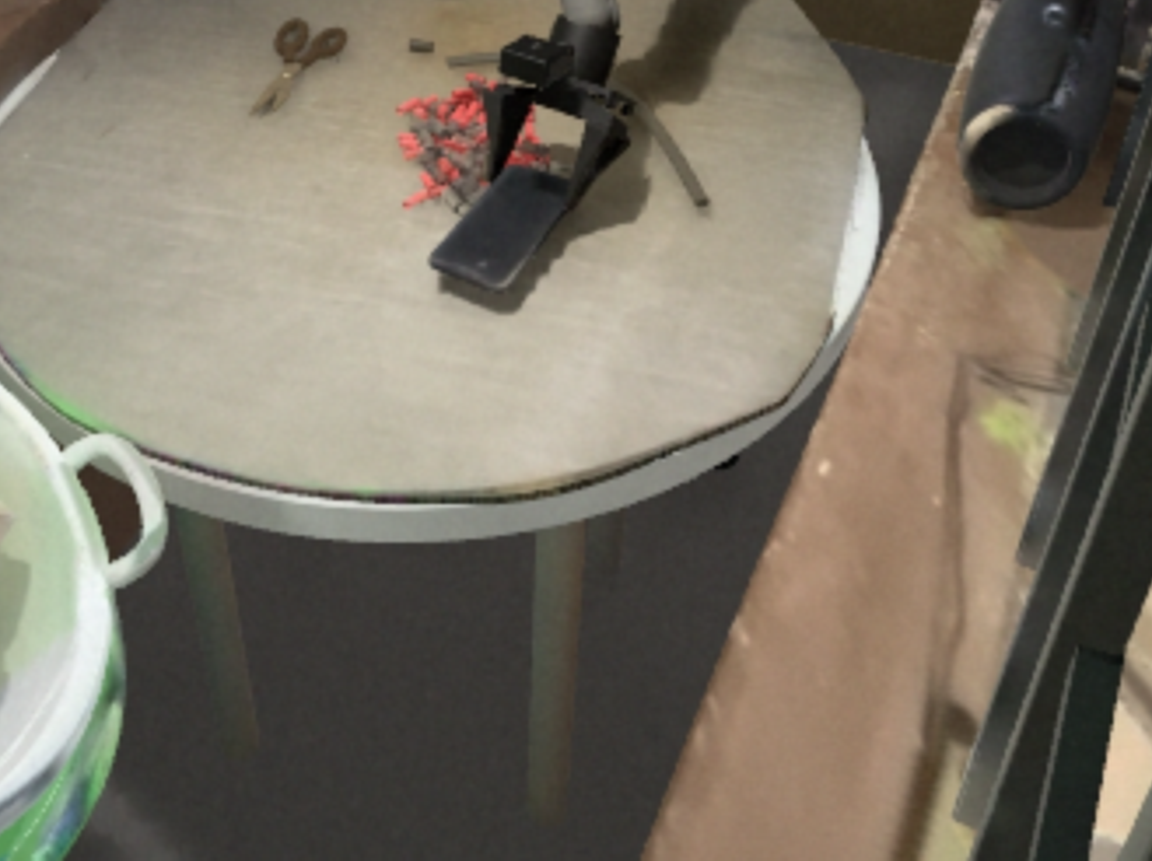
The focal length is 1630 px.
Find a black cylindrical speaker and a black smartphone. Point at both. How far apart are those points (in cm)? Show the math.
Black cylindrical speaker: pixel (1034, 99), depth ≈ 109.3 cm
Black smartphone: pixel (477, 246), depth ≈ 130.5 cm
Offset in the image plane ≈ 37.5 cm
Depth offset = 130.5 - 109.3 = 21.2 cm
Straight-line distance = √(offset in the image plane² + depth offset²) = √(37.5² + 21.2²) = 43.1 cm
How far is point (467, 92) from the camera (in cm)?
149.3
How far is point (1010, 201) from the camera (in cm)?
113.6
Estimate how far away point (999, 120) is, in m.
1.100
